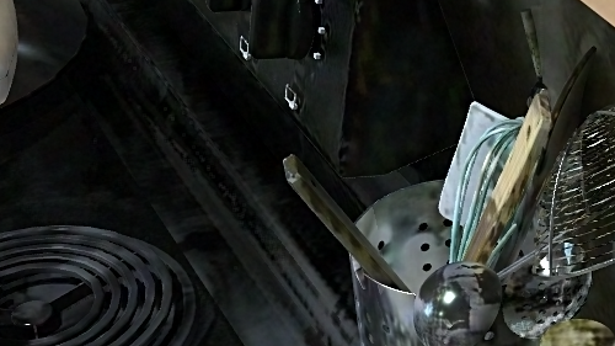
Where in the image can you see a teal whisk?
(480, 197)

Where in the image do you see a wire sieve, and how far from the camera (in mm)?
[609,108], 922 mm

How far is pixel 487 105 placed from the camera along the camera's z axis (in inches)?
48.16

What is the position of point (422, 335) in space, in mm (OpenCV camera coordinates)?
(61, 87, 1003)

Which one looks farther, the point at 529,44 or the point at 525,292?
the point at 529,44

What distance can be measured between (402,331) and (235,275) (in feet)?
0.971

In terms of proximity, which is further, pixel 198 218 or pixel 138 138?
pixel 138 138

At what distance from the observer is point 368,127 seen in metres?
1.118

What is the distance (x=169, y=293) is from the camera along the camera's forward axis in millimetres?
1297

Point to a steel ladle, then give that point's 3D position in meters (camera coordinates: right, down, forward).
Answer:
[474, 296], at (0.088, 0.065, 0.989)

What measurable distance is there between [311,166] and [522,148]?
31.8 centimetres

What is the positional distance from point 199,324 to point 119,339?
6.2 centimetres

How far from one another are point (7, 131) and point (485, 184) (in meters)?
0.591

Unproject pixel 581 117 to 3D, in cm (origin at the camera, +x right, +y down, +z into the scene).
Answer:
(15.9, -3.2, 109.4)

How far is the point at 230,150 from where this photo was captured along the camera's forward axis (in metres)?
1.422

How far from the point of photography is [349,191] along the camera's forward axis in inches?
49.28

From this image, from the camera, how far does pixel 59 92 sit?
1.591 m

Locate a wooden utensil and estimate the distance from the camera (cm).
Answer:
(327,207), 103.4 cm

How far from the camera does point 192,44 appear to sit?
1.545 m

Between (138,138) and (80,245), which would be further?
(138,138)

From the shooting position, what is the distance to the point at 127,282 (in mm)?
1316
